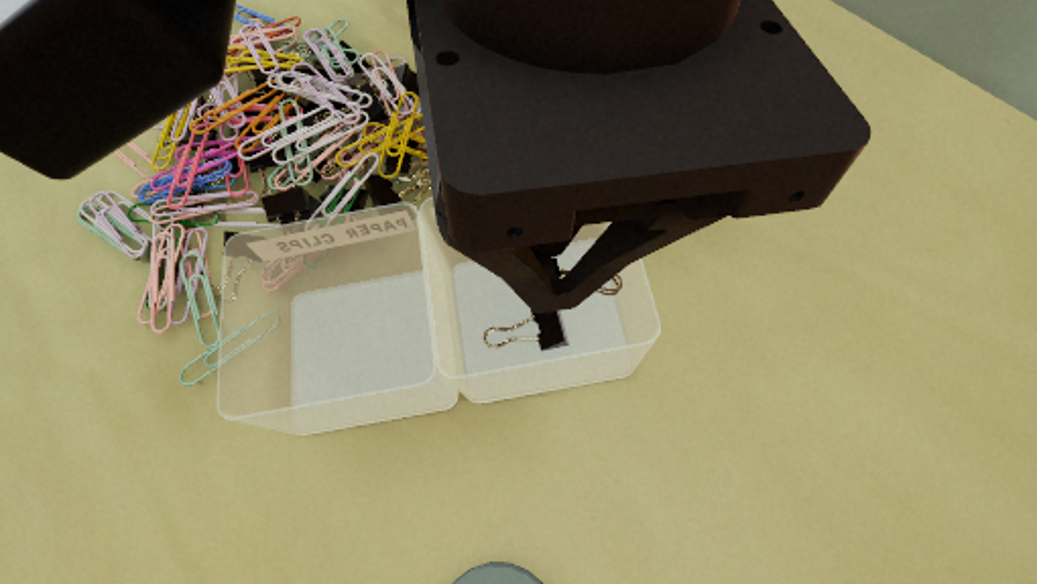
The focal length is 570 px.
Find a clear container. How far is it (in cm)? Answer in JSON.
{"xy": [411, 306], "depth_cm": 25.2}
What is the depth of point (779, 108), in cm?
8.8
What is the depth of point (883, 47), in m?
0.286
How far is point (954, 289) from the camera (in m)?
0.234
